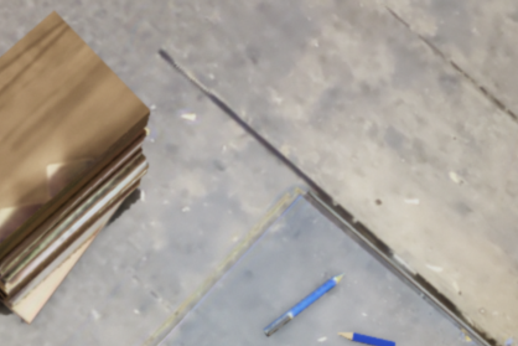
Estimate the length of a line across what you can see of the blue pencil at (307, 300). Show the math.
Physical size ≈ 9.2 cm
Edges: (265, 333), (344, 273)
Size in pixels = √((344 − 265)² + (333 − 273)²) = 99 px
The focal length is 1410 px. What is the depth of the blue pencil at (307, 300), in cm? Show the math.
Depth = focal length × physical size / size in pixels = 1410 × 9.2 / 99 = 131.0 cm
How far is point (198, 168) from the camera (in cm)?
131.7
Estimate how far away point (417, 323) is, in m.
1.277
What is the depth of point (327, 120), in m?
1.321
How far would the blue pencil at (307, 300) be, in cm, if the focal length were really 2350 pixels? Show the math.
Depth = focal length × physical size / size in pixels = 2350 × 9.2 / 99 = 218.4 cm
